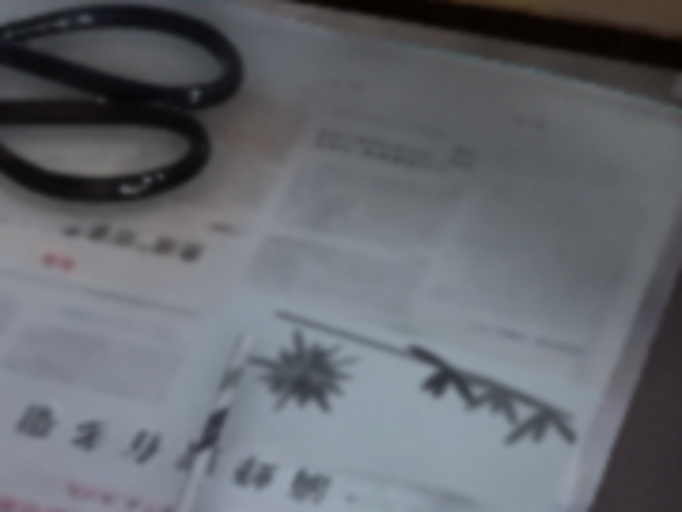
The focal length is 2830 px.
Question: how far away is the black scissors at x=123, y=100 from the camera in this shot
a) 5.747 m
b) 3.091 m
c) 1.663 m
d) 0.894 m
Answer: d)

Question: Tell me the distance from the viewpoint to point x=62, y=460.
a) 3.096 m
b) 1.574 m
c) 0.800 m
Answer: c)

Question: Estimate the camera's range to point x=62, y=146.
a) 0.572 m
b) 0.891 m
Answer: b)

